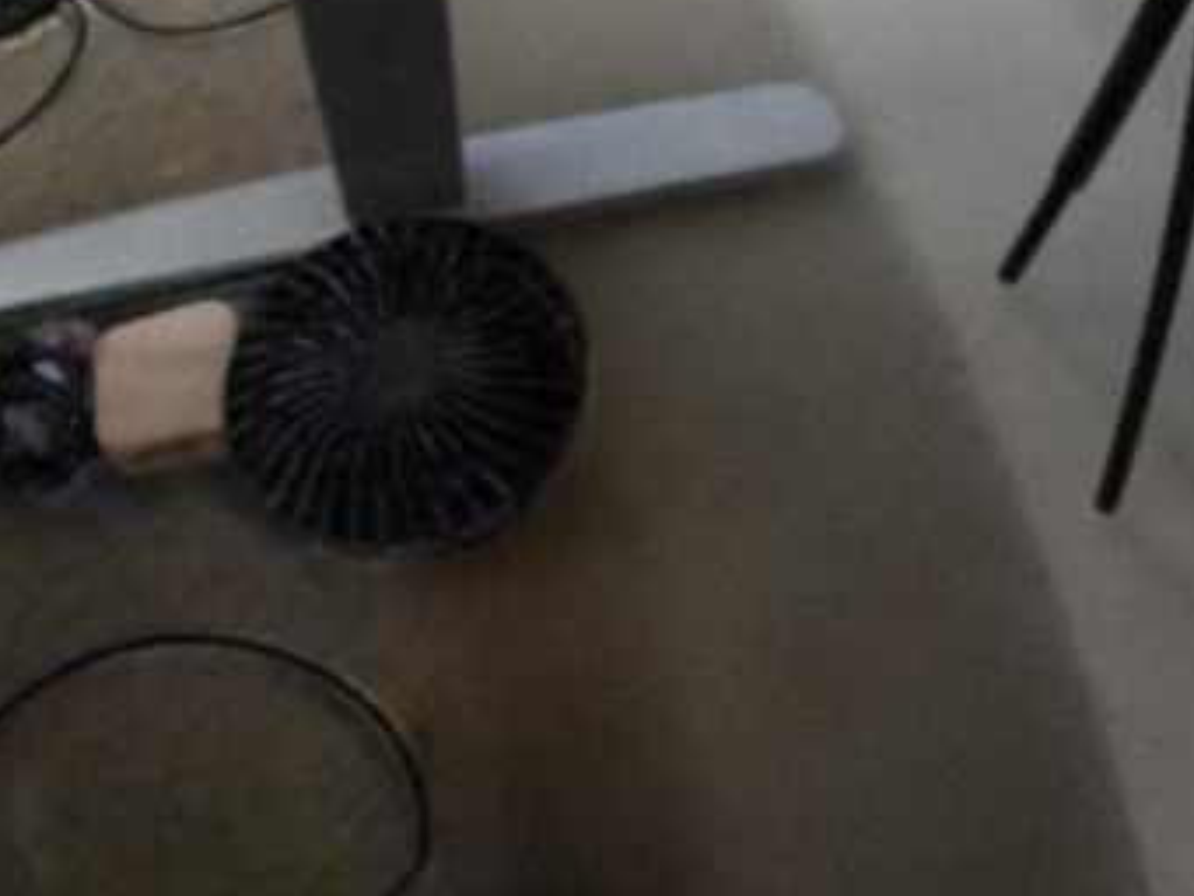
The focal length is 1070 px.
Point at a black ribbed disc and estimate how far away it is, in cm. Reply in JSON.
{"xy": [404, 404], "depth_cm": 55.5}
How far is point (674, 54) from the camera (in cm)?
79.3
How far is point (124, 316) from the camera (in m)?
0.694
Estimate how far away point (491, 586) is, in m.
0.593
